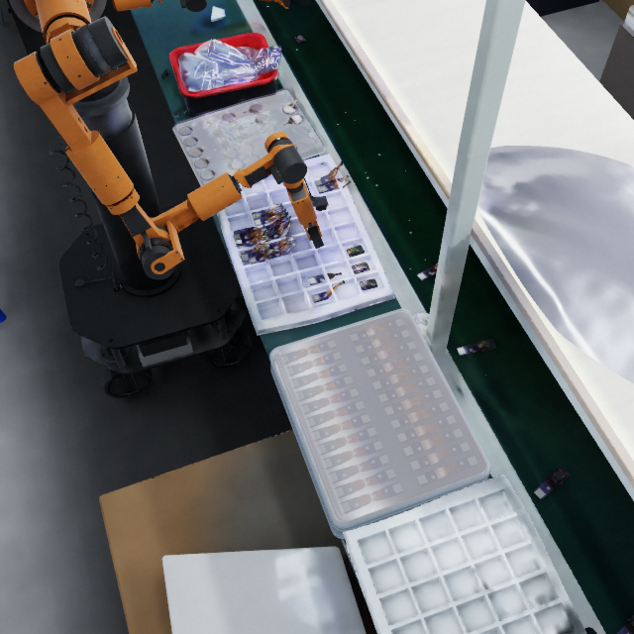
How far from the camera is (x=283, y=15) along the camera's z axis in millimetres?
2385

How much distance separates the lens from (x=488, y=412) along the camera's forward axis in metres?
1.603

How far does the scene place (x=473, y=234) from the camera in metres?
1.329

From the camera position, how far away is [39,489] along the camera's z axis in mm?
2299

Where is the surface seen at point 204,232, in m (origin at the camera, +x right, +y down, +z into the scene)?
(-0.345, -0.260, 2.337)

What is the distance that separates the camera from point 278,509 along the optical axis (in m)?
1.709

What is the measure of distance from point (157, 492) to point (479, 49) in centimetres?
119.0

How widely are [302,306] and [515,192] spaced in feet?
1.931

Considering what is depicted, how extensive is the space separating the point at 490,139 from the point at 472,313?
0.651 metres

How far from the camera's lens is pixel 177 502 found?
172.1 centimetres

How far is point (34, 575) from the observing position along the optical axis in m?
2.157

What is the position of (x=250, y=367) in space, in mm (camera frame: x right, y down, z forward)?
(-222, 166, 2531)

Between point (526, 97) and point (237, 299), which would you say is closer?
point (526, 97)

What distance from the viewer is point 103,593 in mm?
2126

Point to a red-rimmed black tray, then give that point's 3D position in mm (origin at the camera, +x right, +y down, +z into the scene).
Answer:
(215, 101), at (-279, -592, 2094)

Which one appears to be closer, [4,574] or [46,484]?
[4,574]

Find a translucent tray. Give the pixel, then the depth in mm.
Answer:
[362, 452], 1460 mm

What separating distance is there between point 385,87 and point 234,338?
3.505 ft

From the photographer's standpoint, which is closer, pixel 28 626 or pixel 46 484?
pixel 28 626
